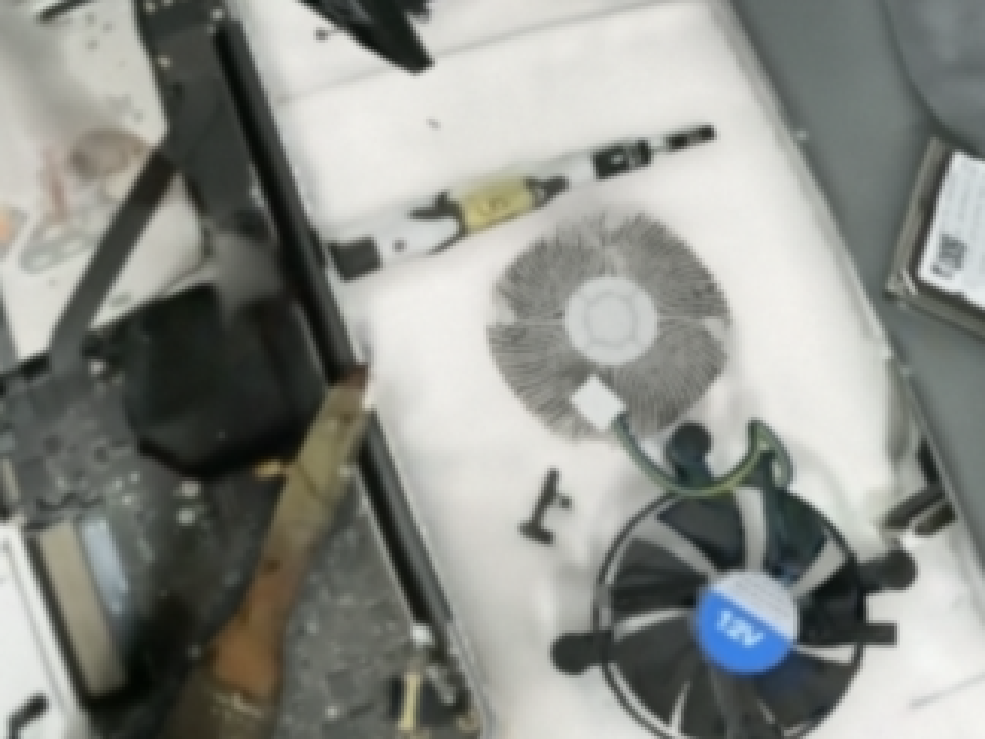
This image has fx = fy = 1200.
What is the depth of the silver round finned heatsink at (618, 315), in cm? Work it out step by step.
Physical size ≈ 8.5 cm
Opposite edges: (526, 408), (688, 246)
Size in pixels = sqrt((688 - 526)^2 + (408 - 246)^2) = 229 px
Depth = focal length * physical size / size in pixels = 1200 * 8.5 / 229 = 44.5 cm
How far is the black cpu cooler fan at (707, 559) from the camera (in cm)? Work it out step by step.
Physical size ≈ 10.1 cm
Opposite edges: (614, 695), (784, 448)
Size in pixels = sqrt((784 - 614)^2 + (695 - 448)^2) = 300 px
Depth = focal length * physical size / size in pixels = 1200 * 10.1 / 300 = 40.4 cm
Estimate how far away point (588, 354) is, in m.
0.43
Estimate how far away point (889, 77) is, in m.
0.43
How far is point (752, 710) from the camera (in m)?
0.39
